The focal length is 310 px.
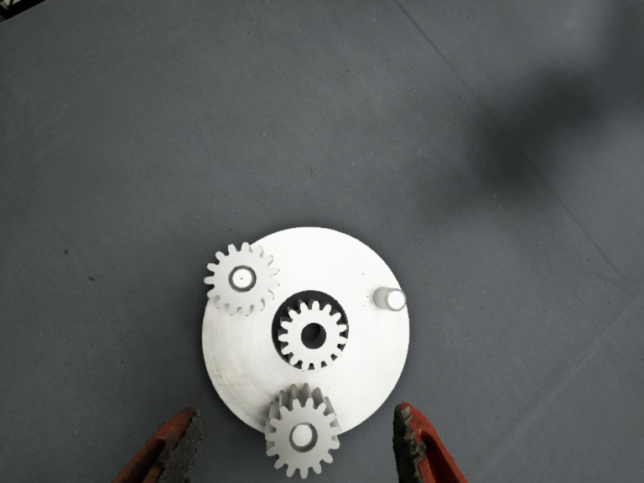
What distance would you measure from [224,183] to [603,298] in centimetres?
30.7

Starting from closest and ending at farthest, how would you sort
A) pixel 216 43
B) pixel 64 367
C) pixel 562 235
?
pixel 64 367 → pixel 216 43 → pixel 562 235

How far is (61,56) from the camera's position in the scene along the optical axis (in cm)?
21.0

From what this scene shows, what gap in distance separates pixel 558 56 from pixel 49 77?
399mm

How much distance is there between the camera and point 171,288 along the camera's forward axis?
20.2 centimetres

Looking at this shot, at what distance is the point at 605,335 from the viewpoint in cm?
24.3

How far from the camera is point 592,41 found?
0.277 m

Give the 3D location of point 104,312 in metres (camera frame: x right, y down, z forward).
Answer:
(-0.137, 0.045, 0.194)

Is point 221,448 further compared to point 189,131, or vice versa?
point 189,131

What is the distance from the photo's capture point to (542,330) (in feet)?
0.773

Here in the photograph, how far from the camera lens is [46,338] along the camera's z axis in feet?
0.617

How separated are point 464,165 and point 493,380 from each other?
16.3 cm

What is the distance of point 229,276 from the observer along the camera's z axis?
0.576 ft

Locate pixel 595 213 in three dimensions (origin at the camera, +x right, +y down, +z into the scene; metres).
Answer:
(0.227, -0.023, 0.255)

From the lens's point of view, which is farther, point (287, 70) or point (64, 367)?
point (287, 70)

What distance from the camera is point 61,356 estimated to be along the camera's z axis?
18.8cm

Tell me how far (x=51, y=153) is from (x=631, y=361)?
1.476 ft
